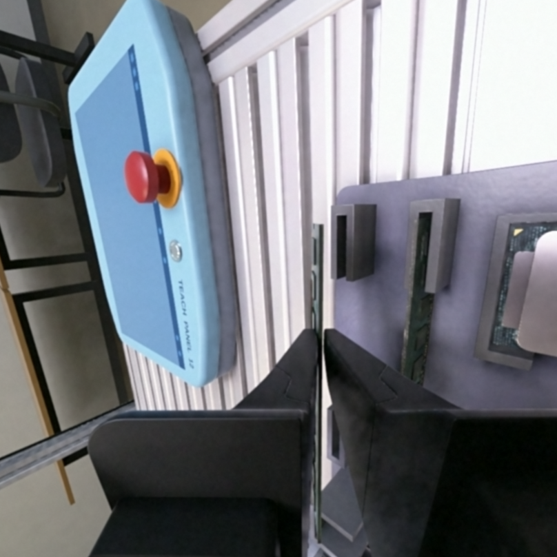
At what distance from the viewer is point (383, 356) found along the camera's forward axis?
155 mm

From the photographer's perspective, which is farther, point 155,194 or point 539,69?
point 155,194

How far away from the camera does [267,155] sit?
0.20m

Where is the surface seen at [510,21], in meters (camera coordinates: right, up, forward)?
(0.081, 0.090, 0.107)

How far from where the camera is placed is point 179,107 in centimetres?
19.8

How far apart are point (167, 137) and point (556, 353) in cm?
23.6

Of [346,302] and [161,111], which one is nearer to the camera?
[346,302]

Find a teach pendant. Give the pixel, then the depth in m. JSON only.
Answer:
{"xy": [120, 131], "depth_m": 0.252}

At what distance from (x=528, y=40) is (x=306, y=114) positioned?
0.346 ft

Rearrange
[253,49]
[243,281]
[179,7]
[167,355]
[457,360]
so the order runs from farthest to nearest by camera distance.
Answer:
1. [179,7]
2. [167,355]
3. [243,281]
4. [253,49]
5. [457,360]

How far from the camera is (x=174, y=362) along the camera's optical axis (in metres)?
0.27

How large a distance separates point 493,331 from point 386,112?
4.25 inches

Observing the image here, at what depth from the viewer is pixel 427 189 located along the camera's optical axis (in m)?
0.13

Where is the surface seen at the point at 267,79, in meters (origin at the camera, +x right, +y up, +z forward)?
(-0.007, 0.120, 0.185)

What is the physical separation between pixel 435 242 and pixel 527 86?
2.44 inches

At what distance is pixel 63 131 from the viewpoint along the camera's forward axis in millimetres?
1454

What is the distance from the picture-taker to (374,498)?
0.194 ft

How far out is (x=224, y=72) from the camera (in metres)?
0.21
